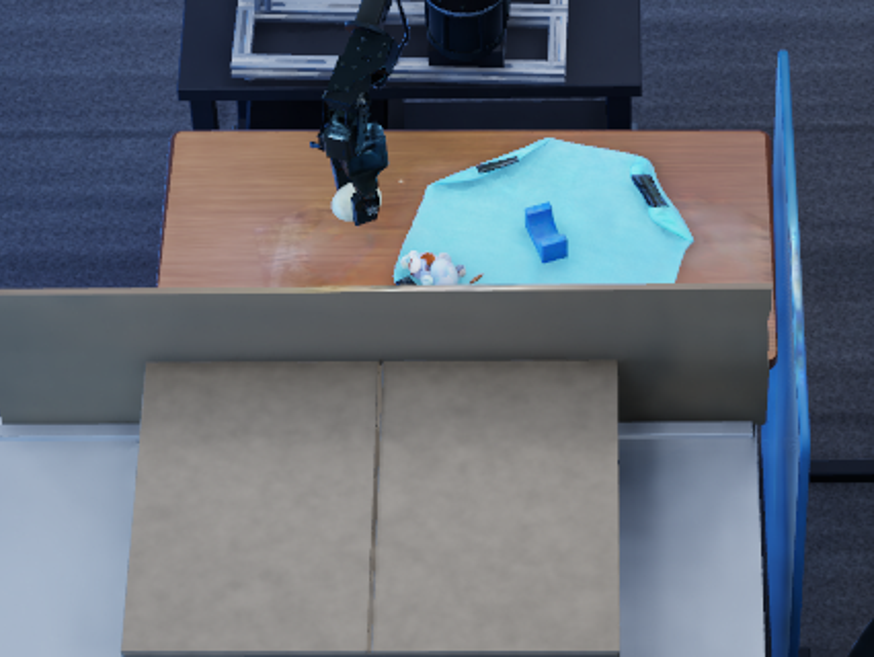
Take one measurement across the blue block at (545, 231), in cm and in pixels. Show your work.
Physical size ≈ 6.6 cm
Opposite edges: (532, 205), (559, 258)
Apparent size = sqrt((559 - 532)^2 + (258 - 205)^2) = 59 px
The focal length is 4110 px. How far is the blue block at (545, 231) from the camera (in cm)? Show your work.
Depth = focal length * physical size / apparent size = 4110 * 6.6 / 59 = 459.8 cm
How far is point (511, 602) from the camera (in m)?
4.14
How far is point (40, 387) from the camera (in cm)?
441.5
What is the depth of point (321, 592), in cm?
415.6
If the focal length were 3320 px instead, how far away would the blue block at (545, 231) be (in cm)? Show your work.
Depth = focal length * physical size / apparent size = 3320 * 6.6 / 59 = 371.4 cm
